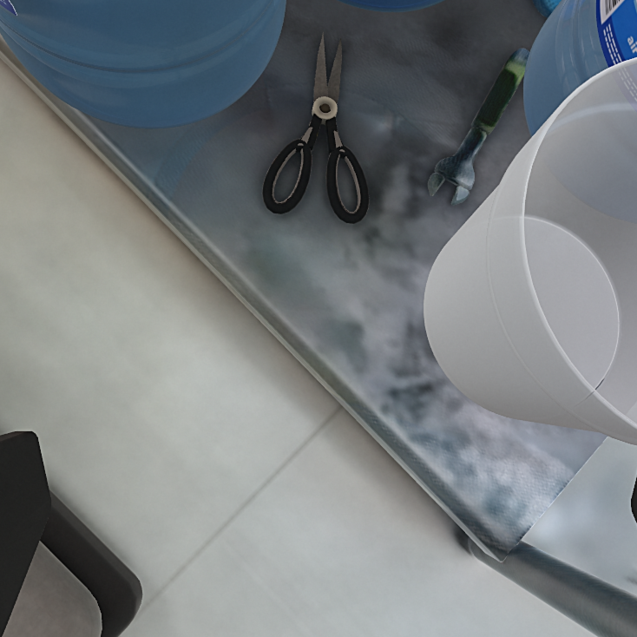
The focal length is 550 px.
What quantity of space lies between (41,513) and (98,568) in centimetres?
45.1

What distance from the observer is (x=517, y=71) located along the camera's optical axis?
589mm

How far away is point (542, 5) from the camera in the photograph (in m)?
0.61

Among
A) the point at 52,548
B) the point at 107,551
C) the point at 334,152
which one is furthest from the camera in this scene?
the point at 334,152

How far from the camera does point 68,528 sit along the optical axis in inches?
18.73

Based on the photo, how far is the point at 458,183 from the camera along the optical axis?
1.854 feet

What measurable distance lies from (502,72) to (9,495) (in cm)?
63.2

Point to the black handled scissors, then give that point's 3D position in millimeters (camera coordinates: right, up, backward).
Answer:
[336, 148], at (18, 169, -552)

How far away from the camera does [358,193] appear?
0.55 m

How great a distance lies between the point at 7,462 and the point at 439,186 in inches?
21.16

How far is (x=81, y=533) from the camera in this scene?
0.48 m

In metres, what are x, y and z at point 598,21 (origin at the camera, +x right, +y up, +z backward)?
(0.234, 0.248, -0.462)

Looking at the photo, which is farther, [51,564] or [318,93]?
[318,93]

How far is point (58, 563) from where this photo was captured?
1.398 feet

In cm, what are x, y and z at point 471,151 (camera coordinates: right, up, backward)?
(15.8, 17.2, -57.1)

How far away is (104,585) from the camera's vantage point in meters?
0.46

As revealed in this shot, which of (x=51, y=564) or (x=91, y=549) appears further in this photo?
(x=91, y=549)

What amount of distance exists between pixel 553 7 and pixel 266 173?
0.37 metres
